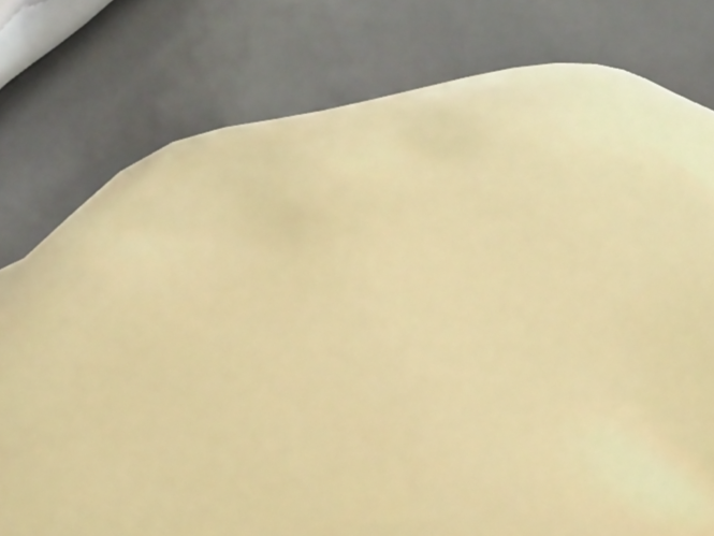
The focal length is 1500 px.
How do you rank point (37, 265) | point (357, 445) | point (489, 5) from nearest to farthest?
point (357, 445), point (37, 265), point (489, 5)

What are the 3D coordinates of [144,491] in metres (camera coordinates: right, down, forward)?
(-0.025, 0.026, 0.175)

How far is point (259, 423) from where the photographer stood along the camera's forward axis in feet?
0.60

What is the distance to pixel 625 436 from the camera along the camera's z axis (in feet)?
0.60

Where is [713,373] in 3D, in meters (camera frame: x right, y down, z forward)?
(0.045, 0.013, 0.191)

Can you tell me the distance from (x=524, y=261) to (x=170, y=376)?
50mm

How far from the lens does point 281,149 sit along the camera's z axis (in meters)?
0.22

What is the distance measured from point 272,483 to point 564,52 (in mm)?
160

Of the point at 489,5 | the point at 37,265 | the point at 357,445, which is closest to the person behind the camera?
the point at 357,445

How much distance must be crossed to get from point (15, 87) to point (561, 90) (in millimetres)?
122

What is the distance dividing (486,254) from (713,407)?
0.04 meters

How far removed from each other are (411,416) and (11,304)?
58mm

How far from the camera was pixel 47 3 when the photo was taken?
297 mm

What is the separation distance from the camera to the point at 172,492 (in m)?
0.18

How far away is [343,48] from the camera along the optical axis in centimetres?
31.1

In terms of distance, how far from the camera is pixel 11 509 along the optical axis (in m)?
0.17

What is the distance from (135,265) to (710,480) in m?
0.08

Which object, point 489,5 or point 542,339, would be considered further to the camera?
point 489,5

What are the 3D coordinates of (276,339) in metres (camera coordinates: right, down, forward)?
(-0.010, 0.009, 0.190)

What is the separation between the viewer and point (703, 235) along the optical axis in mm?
208

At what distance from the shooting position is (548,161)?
0.715 feet

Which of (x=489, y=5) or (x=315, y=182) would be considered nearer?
(x=315, y=182)
